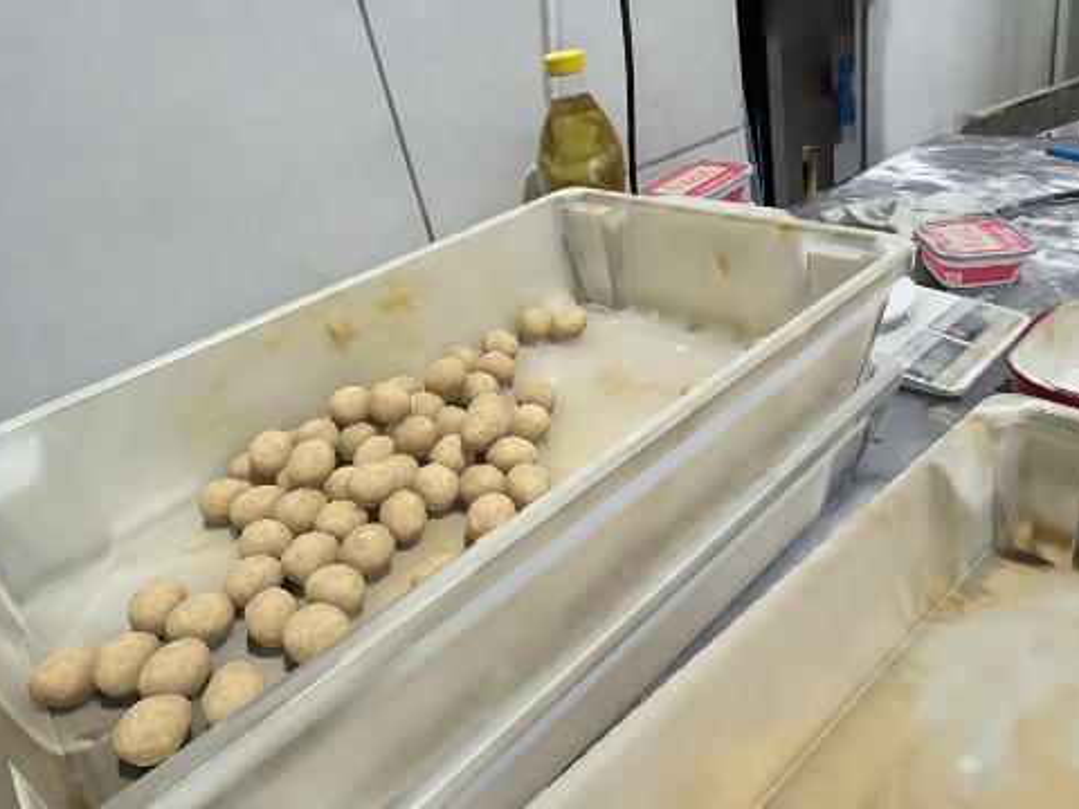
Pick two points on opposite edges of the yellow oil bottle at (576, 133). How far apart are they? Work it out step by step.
Physical span ≈ 6.8 cm
Edge pixels: (539, 134), (615, 132)
Apparent span = √((615 - 539)² + (134 - 132)²) = 76 px
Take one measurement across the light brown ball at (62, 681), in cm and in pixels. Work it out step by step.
Physical span ≈ 2.5 cm
Edge pixels: (62, 647), (62, 705)
Apparent span = 705 - 647 = 58 px
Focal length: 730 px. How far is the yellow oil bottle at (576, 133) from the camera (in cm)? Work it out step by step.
Depth = focal length · physical span / apparent span = 730 · 6.8 / 76 = 65.3 cm
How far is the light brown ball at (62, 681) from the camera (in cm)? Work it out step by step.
Depth = focal length · physical span / apparent span = 730 · 2.5 / 58 = 31.5 cm
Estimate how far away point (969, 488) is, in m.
0.405
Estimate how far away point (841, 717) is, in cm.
36.0
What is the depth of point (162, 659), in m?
0.326
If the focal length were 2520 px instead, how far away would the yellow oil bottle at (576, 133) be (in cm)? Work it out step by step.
Depth = focal length · physical span / apparent span = 2520 · 6.8 / 76 = 225.5 cm
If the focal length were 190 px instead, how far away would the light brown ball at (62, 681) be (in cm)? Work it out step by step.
Depth = focal length · physical span / apparent span = 190 · 2.5 / 58 = 8.2 cm
